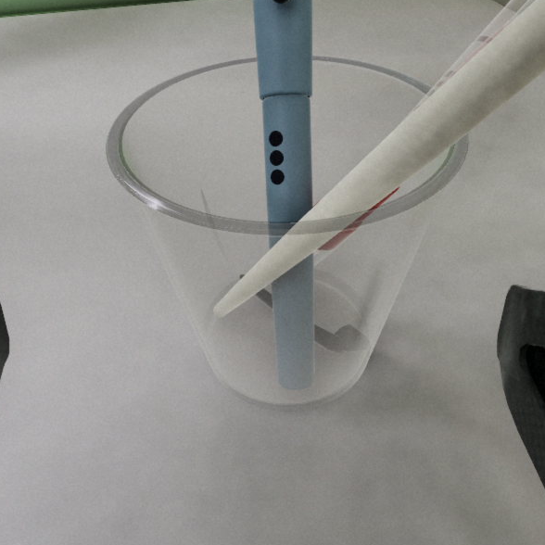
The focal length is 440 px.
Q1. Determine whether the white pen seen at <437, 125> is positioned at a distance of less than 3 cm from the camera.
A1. no

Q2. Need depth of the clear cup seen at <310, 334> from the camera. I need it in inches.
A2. 3.6 in

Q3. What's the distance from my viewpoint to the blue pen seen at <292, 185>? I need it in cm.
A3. 10.8 cm

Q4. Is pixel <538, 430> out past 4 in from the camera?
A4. no

